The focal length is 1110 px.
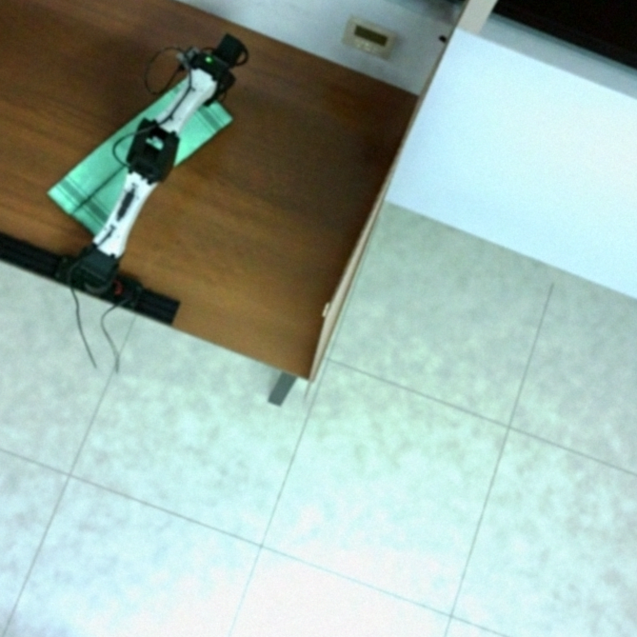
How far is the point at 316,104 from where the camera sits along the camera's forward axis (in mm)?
2796

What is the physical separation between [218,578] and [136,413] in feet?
1.778

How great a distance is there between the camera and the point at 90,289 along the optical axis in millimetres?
2545

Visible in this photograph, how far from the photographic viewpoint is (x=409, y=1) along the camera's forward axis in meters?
2.478

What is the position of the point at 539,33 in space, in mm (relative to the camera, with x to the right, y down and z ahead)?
(496, -640, 2480)

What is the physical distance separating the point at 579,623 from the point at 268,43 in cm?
192.4

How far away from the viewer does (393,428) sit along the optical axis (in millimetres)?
3395

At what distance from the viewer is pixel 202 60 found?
2.438 m

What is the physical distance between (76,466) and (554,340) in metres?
1.533

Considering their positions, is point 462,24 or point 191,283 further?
point 191,283

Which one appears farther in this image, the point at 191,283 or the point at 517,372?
the point at 517,372

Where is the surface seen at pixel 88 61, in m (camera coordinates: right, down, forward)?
(-0.574, -0.641, 2.747)

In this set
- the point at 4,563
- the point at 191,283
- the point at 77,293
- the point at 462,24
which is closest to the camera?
the point at 462,24

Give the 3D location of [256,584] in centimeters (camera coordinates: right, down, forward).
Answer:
(-18.1, 77.6, 323.8)

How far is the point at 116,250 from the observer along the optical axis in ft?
8.026

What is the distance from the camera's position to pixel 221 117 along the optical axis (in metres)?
2.746

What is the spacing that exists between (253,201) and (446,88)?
0.558 m

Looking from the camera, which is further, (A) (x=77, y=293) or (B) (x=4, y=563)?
(A) (x=77, y=293)

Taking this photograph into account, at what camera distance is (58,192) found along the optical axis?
265.0 centimetres

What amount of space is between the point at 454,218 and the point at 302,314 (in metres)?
1.011

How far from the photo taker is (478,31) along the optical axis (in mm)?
2466

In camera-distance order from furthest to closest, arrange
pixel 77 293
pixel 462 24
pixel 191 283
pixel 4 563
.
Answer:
1. pixel 77 293
2. pixel 4 563
3. pixel 191 283
4. pixel 462 24

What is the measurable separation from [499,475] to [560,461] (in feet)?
0.661
